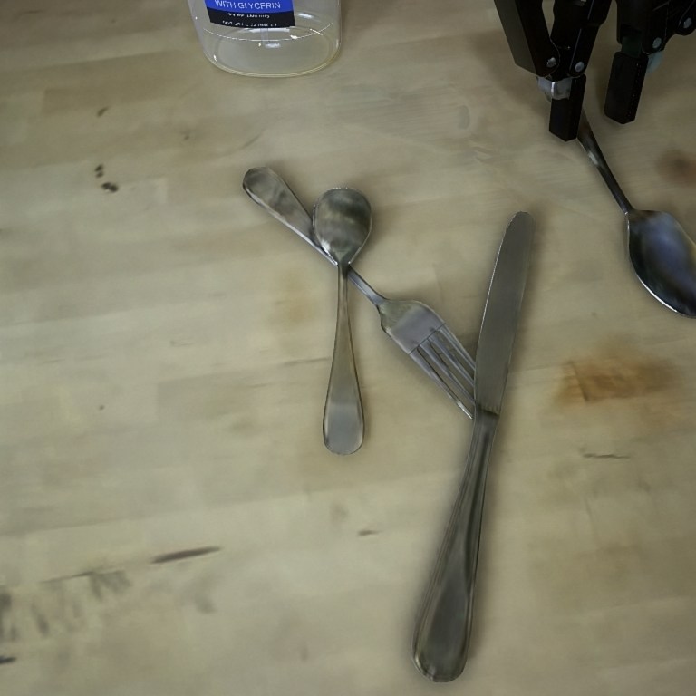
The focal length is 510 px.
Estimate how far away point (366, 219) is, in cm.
29.7
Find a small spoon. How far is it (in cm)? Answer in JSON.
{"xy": [350, 207], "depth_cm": 29.7}
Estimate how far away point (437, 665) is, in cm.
21.4
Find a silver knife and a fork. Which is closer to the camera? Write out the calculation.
Silver knife: at (445, 594), depth ≈ 22.4 cm
Fork: at (406, 331), depth ≈ 26.6 cm
Depths: 22.4 < 26.6
Closer to the camera: silver knife
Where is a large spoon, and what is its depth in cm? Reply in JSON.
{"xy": [653, 265], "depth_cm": 28.2}
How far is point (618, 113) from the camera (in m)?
0.318
